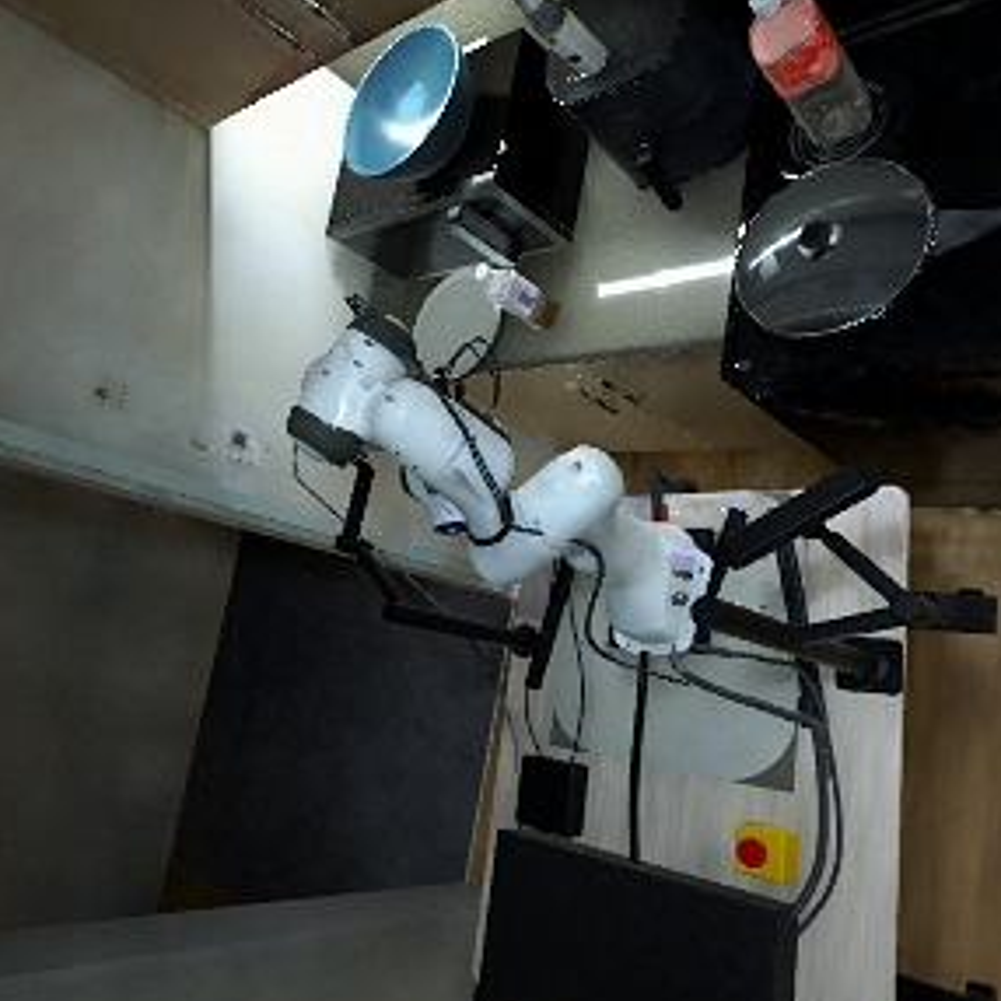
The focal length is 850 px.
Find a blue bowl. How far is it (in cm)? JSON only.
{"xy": [393, 110], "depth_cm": 169.3}
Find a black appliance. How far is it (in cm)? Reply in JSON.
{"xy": [722, 131], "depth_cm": 143.4}
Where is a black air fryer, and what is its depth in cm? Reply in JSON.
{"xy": [680, 54], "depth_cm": 131.0}
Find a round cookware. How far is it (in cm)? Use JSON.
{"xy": [806, 236], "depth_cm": 118.9}
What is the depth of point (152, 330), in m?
1.609
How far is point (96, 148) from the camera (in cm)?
152.5
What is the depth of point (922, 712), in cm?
184.4
